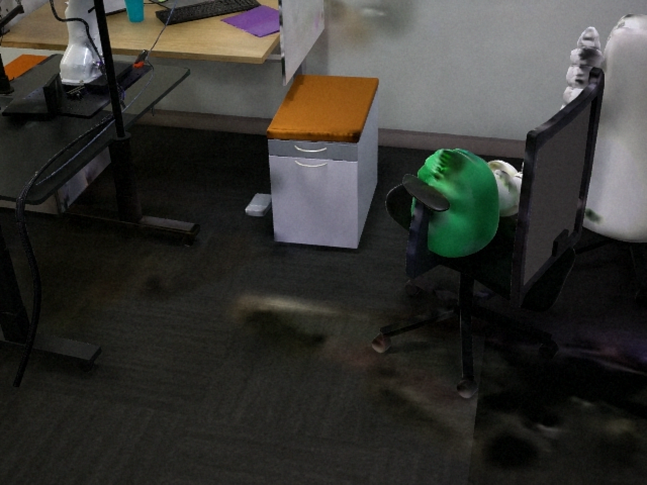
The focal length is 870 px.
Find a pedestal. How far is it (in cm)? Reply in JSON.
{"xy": [317, 120], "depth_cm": 337.0}
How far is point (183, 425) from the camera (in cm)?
275.7
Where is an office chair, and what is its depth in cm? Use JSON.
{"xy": [510, 237], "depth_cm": 274.8}
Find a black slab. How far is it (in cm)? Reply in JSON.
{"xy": [12, 109], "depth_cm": 293.6}
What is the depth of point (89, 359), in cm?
291.5
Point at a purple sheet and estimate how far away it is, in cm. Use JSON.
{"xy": [260, 22], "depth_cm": 366.4}
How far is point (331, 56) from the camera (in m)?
4.149
